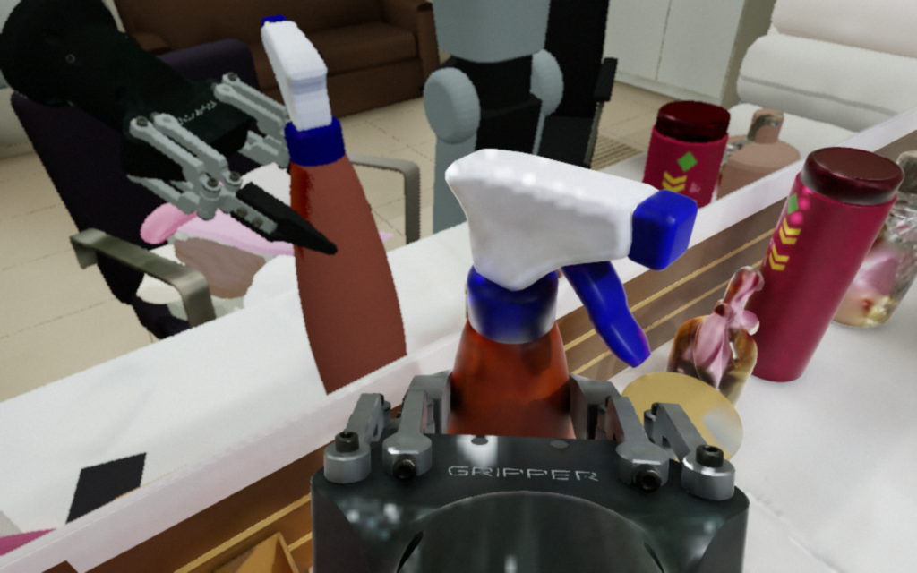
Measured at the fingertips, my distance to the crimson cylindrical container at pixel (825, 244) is 28.8 cm.
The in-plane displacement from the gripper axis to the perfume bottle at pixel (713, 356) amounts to 14.1 cm to the right and 2.9 cm down.
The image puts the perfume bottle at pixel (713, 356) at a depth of 36.5 cm.
